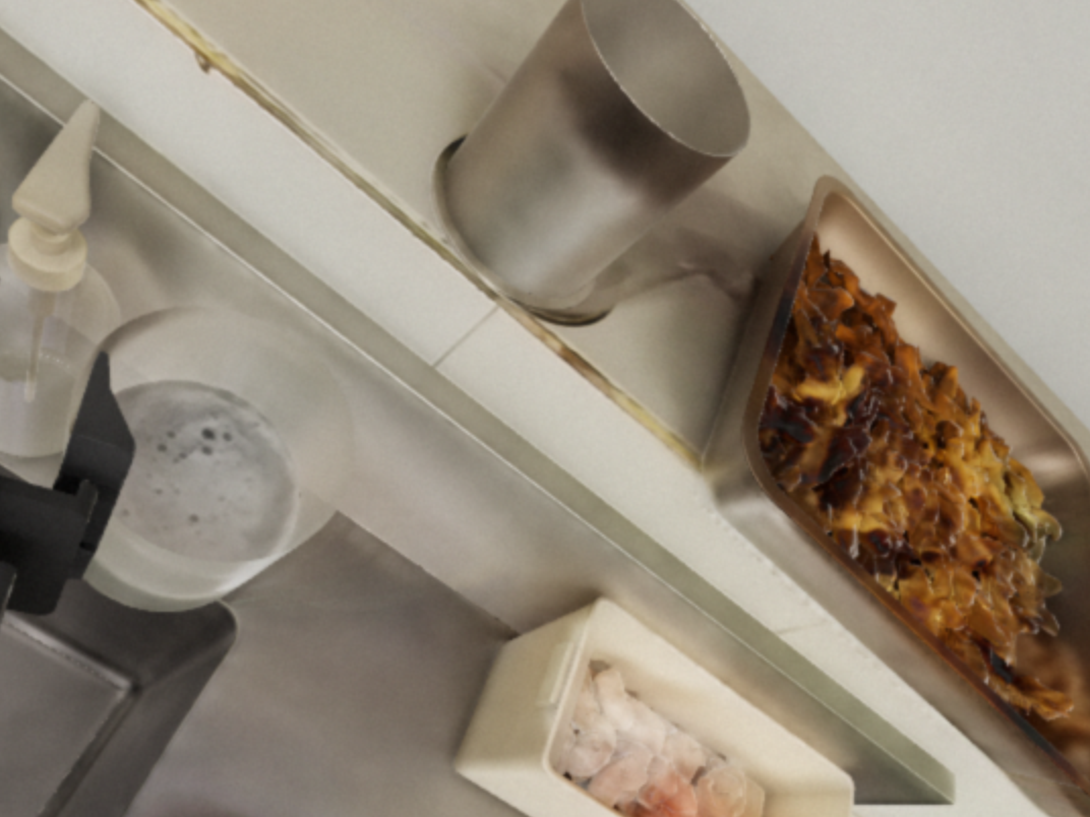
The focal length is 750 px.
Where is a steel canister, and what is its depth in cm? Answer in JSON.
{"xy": [558, 159], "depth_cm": 32.0}
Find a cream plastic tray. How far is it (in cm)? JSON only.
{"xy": [521, 712], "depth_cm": 49.3}
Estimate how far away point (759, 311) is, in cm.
48.8
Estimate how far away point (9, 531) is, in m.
0.235
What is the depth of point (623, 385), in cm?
40.8
